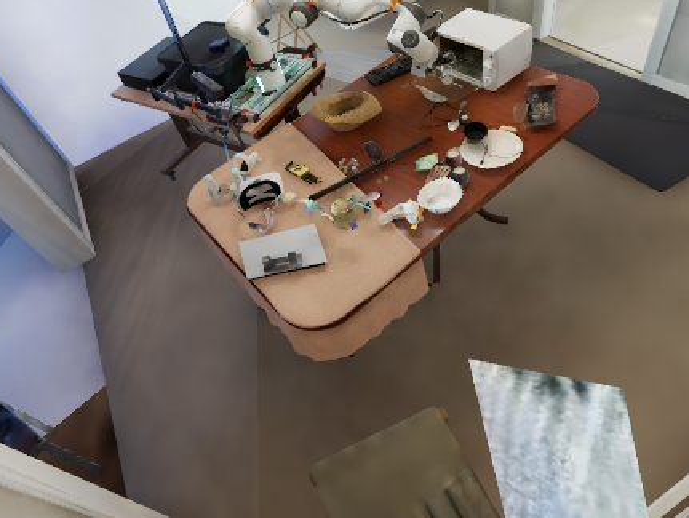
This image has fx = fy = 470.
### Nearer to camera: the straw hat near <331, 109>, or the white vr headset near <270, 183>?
Going with the white vr headset.

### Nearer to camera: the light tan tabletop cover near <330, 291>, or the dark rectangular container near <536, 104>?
Going with the light tan tabletop cover.

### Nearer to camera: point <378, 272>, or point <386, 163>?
Going with point <378, 272>.

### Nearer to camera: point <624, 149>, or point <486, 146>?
Going with point <486, 146>.

